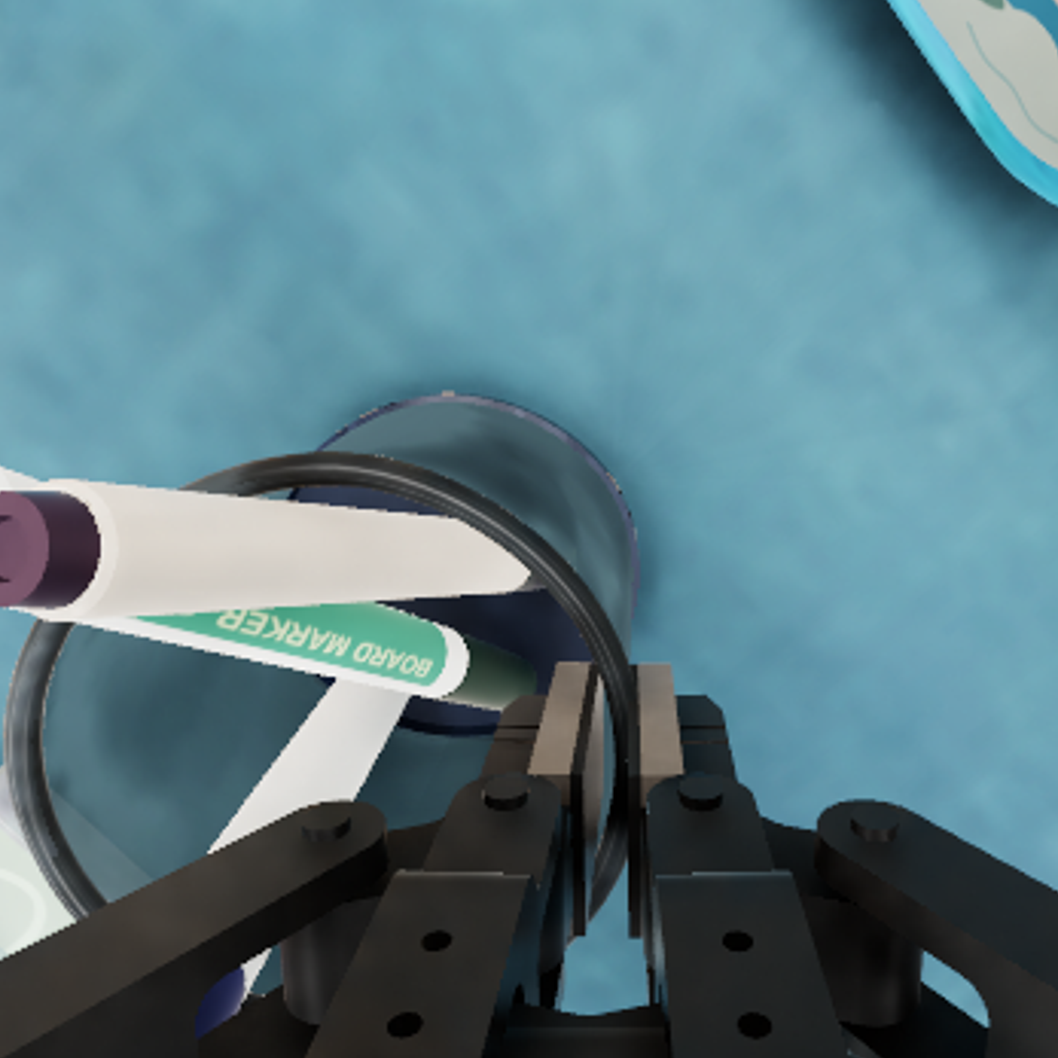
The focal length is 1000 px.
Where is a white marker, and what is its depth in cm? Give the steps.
Location: (190, 562)
Edges: (243, 496), (243, 609)
Apparent span = 609 - 496 = 113 px
Actual span ≈ 1.3 cm
Depth = focal length · actual span / apparent span = 1000 · 1.3 / 113 = 11.5 cm
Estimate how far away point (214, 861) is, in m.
0.10
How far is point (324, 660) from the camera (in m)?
0.15
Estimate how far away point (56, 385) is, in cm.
22.5
